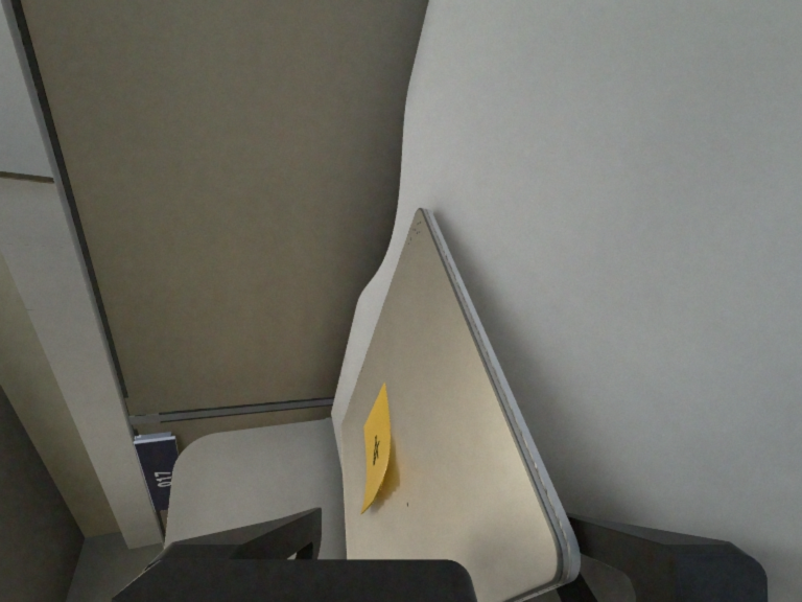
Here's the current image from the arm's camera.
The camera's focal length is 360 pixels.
Give the two-axis move, ignoring depth, that centers the gripper on the surface at x=406, y=35.
1) left by 0.7 cm; down by 32.6 cm
2) left by 0.7 cm; up by 32.6 cm
2)
Can you see if the yellow sticky note is left of the fingertips?
1) Yes
2) No
1)
Is the surface at x=443, y=4 further left than the gripper is?
1) Yes
2) No
2)
Range to the yellow sticky note?
1) 30.7 cm
2) 20.2 cm
1)
to reach the surface at x=215, y=106 the gripper should move how much each direction in its frame
1) right by 16.5 cm; down by 26.0 cm; forward by 13.8 cm
2) right by 16.5 cm; up by 26.0 cm; forward by 13.8 cm
3) left by 16.5 cm; down by 26.0 cm; forward by 13.8 cm
4) left by 16.5 cm; up by 26.0 cm; forward by 13.8 cm
4)
Project the fingertip-to-surface at x=406, y=35 vector onto the approach axis: how long is it?
1) 1.7 cm
2) 7.1 cm
3) 14.4 cm
4) 3.5 cm
3)
From the camera, how far is the surface at x=443, y=4?
1) 43.9 cm
2) 25.4 cm
2)
